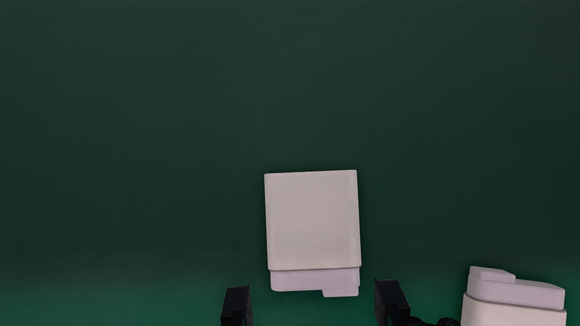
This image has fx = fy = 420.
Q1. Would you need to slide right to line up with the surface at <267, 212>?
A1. no

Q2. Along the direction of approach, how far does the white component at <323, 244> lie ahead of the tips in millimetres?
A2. approximately 16 millimetres

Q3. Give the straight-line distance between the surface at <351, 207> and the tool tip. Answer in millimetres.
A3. approximately 40 millimetres

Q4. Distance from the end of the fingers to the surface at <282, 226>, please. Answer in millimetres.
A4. approximately 31 millimetres

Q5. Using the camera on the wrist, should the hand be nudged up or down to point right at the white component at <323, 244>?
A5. up

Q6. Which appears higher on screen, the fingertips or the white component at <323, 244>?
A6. the white component at <323, 244>

